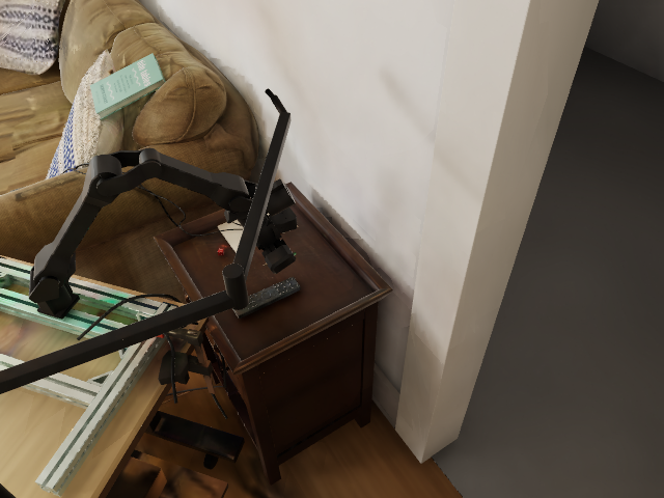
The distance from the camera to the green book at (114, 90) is 1.74 meters.
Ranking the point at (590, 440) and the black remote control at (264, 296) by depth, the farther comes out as the point at (590, 440).
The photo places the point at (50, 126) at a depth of 2.20 meters.
